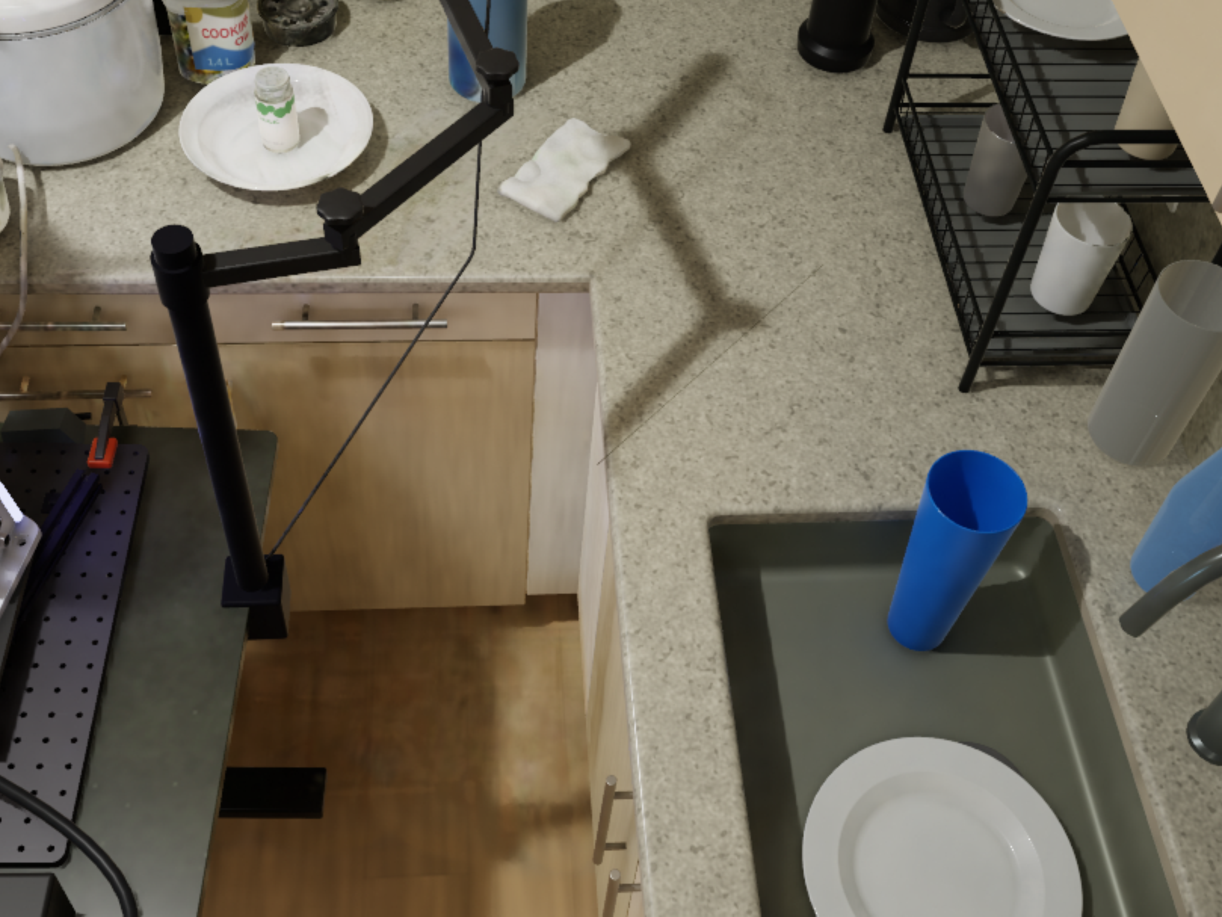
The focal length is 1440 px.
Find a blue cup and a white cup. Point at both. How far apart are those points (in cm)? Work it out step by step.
Blue cup: pixel (955, 552), depth ≈ 133.9 cm
White cup: pixel (1094, 250), depth ≈ 150.5 cm
Gap in the image plane ≈ 34.6 cm
Depth gap = 150.5 - 133.9 = 16.6 cm
Straight-line distance = √(gap in the image plane² + depth gap²) = √(34.6² + 16.6²) = 38.4 cm
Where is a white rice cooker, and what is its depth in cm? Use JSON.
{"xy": [44, 59], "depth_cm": 158.0}
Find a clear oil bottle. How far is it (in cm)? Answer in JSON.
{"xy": [216, 30], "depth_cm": 175.8}
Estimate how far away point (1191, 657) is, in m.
1.375
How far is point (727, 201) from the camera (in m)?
1.748
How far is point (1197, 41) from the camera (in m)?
0.937
